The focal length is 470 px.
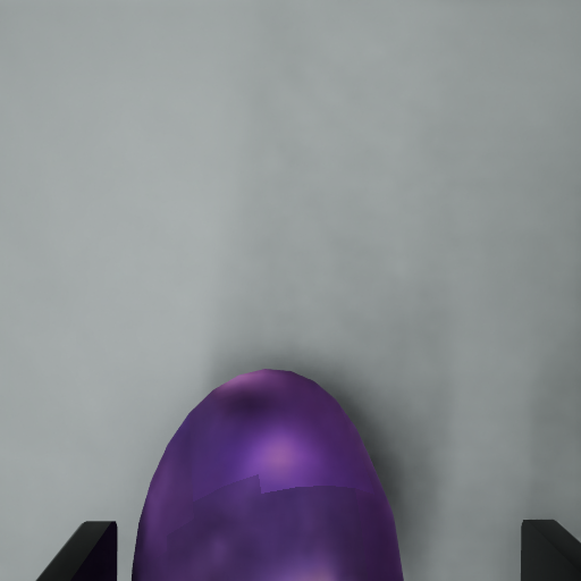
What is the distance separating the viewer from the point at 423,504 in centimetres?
13.4

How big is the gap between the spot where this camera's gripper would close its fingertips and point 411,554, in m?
0.038

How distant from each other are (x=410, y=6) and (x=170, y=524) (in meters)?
0.146

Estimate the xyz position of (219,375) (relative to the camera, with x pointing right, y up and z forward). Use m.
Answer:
(-0.021, -0.025, 0.138)

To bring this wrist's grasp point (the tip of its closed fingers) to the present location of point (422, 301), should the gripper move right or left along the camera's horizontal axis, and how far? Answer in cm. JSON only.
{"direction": "right", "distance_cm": 3.1}

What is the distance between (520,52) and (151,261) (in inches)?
4.81

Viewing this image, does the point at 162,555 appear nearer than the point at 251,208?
Yes

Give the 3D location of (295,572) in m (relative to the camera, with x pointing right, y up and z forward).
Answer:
(0.001, -0.046, 0.076)

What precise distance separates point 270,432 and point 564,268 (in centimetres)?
9.6

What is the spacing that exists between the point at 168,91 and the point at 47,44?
4.1 centimetres

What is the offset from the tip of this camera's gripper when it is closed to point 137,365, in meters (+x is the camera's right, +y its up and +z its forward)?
(-0.052, 0.036, 0.026)

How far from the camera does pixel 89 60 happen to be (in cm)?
14.2

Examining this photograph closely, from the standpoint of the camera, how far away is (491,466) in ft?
0.434

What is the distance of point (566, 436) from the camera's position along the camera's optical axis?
0.131 meters

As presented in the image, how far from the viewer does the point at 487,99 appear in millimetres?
134

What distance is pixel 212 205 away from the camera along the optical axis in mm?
139

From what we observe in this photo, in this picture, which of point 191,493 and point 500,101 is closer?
point 191,493

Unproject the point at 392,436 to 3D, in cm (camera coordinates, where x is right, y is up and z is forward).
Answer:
(2.9, -4.2, 13.4)

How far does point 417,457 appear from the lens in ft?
0.439

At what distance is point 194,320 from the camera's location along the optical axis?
0.456ft

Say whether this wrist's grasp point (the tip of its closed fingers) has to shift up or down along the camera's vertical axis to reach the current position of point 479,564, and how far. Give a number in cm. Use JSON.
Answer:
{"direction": "down", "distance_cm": 1.9}

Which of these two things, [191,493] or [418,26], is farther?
[418,26]

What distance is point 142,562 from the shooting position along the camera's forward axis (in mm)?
91

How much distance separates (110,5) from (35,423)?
0.129 m

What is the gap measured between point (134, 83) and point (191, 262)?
5.7cm
